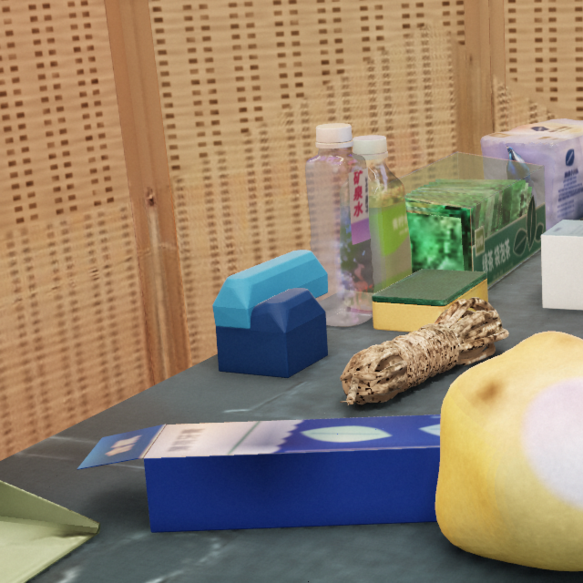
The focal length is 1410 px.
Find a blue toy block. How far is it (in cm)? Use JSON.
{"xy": [266, 320], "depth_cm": 109.9}
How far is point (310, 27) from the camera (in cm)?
199.7
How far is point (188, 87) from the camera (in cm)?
195.1
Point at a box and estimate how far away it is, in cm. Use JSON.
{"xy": [575, 266], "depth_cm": 125.4}
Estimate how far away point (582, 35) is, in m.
2.063
